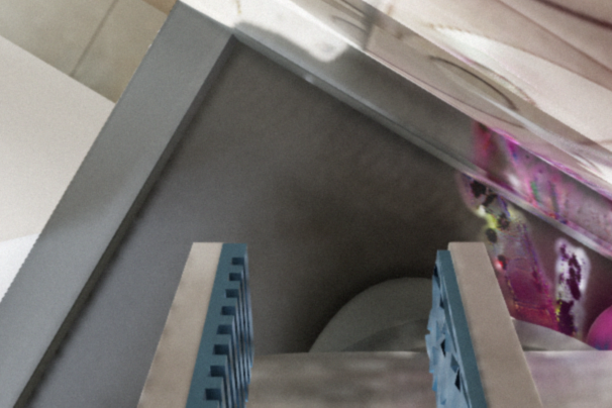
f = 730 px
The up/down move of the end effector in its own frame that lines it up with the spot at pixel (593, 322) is 204 millimetres down.
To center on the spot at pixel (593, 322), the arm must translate right.
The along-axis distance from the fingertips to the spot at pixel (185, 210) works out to 256 millimetres.
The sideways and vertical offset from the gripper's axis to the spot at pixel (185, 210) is 87 millimetres left and 146 millimetres down.
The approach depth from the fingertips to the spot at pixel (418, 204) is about 258 millimetres.
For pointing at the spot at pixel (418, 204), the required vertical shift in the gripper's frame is down.
